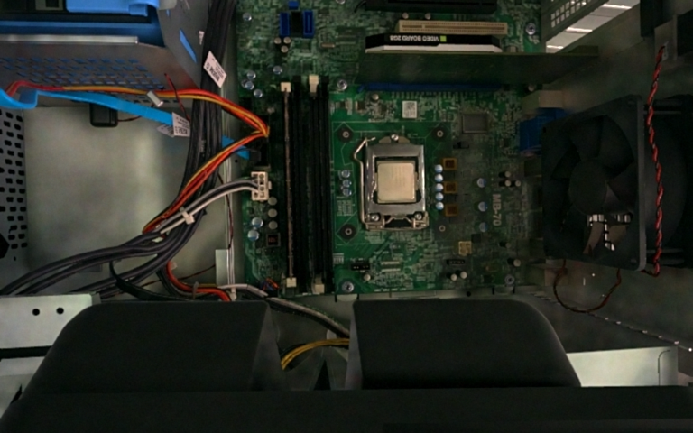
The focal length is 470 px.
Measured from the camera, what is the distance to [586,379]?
236 mm

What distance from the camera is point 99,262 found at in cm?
25.2

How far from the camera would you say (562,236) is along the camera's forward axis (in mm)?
314

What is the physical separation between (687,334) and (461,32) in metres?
0.248

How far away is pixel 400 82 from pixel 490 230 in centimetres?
13.8

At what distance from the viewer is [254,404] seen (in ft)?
0.120

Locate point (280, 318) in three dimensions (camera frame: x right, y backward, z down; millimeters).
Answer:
(-52, -366, 80)

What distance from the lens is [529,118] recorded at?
14.93 inches

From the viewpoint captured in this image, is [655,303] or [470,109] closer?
[655,303]

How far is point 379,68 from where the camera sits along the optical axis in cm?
31.8

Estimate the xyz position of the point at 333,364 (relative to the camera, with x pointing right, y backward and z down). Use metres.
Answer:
(-0.003, -0.120, 0.038)

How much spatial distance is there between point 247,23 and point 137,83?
10.5cm

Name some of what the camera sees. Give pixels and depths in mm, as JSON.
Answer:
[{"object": "blue data cable", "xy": [184, 129], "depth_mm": 310}, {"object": "installed ram module", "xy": [290, 238], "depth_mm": 324}, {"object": "cpu chip", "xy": [396, 173], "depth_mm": 359}]

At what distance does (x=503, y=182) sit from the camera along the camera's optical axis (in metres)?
0.367

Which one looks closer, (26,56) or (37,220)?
(26,56)

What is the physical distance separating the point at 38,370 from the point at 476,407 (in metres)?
0.038

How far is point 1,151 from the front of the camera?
32.7 centimetres

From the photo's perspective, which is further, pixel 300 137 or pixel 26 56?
pixel 300 137
